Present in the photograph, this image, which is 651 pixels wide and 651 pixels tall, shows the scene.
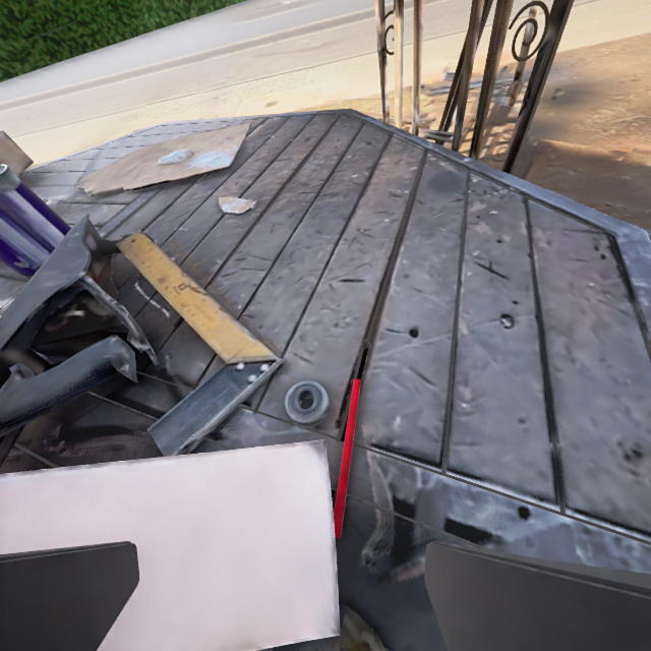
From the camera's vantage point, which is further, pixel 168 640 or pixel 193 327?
pixel 193 327

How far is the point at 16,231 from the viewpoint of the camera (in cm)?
40.1

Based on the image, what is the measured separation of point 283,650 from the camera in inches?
6.34

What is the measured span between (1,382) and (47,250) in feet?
0.908

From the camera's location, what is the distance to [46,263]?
32.2 cm

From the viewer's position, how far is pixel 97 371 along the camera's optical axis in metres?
0.260

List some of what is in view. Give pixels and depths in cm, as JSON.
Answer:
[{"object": "small grey ring", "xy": [318, 404], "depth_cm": 23.9}, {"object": "small flat scrap", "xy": [238, 208], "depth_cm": 47.2}, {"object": "brown cardboard sheet", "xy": [150, 162], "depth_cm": 66.9}, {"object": "yellow square ruler", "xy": [246, 372], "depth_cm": 26.5}, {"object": "red pencil", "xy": [351, 416], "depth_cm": 23.1}]

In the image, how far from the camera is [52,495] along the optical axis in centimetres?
13.8

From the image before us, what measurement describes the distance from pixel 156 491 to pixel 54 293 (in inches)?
11.09

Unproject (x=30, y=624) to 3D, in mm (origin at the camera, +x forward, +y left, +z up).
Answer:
(46, 49, -49)

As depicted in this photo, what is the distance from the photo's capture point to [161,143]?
74.8 cm

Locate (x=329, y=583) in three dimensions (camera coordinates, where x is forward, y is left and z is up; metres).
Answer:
(0.117, -0.001, -0.108)

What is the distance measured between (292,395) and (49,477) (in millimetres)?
155

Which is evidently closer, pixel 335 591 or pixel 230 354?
pixel 335 591

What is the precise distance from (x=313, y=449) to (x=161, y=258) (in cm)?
33.7

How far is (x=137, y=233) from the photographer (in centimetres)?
39.3

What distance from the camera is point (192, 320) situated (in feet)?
1.023
